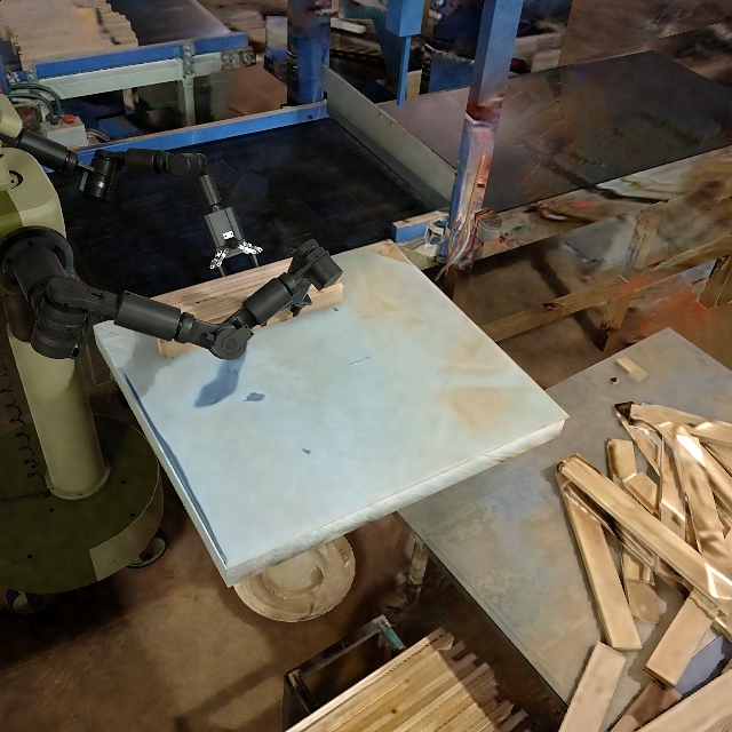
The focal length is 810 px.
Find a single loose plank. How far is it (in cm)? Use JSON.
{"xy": [591, 707], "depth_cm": 167.8}
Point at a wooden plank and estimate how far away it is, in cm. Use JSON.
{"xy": [693, 625], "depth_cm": 179.6}
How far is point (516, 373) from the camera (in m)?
2.089
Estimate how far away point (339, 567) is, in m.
2.676
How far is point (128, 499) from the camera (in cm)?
242.8
